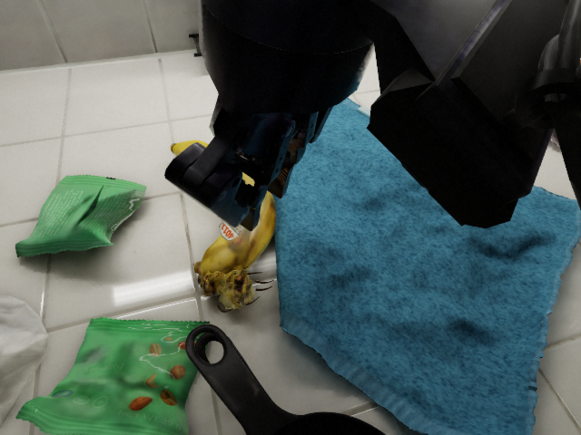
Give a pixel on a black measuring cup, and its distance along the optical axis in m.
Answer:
[236, 379], 0.205 m

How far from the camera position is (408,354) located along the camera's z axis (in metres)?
0.269

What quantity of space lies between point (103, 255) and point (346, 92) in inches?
9.94

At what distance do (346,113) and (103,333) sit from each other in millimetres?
322

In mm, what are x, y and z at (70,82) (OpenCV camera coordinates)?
(-271, -167, 470)

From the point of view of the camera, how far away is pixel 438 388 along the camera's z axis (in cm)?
25.3

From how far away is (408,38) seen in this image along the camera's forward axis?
9.7 cm

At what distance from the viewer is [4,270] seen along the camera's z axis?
0.305 metres

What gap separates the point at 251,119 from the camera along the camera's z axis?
6.32 inches

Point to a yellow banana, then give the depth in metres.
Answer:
(232, 248), 0.296 metres

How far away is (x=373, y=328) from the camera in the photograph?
0.277 metres

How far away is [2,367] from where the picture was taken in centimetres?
24.6

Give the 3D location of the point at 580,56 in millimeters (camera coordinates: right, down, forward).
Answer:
(65, -36, 86)

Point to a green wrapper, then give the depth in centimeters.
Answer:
(74, 213), 32.7 centimeters

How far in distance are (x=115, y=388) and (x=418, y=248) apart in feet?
0.788

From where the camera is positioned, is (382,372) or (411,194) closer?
(382,372)

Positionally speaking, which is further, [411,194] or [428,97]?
[411,194]

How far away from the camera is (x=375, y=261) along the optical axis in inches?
12.13

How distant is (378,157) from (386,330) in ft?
0.510

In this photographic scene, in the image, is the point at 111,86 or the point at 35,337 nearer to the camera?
the point at 35,337
